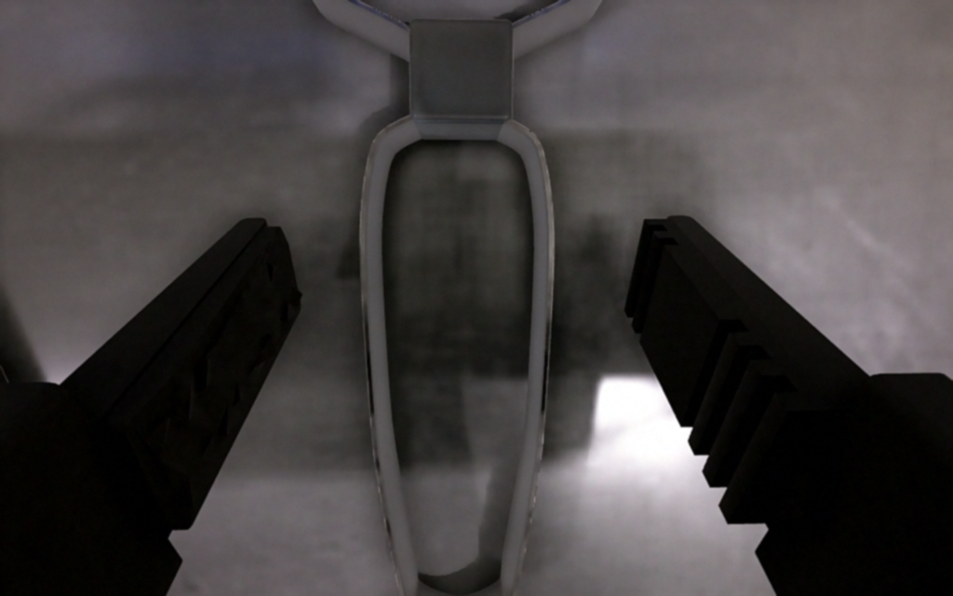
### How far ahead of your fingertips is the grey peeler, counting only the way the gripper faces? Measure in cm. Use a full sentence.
Only counting the approach direction, the grey peeler is forward of the fingertip plane by 1.2 cm.

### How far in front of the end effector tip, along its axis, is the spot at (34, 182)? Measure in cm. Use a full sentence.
Projected onto the approach axis, the distance from the fingertips to the spot at (34, 182) comes to 1.7 cm.

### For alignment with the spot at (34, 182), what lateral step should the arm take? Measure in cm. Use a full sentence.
Measured sideways from the fingers, the position of the spot at (34, 182) is 7.4 cm left.

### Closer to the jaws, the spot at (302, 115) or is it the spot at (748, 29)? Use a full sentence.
Looking at the spot at (302, 115) and the spot at (748, 29), the one closer to the robot's fingers is the spot at (302, 115).

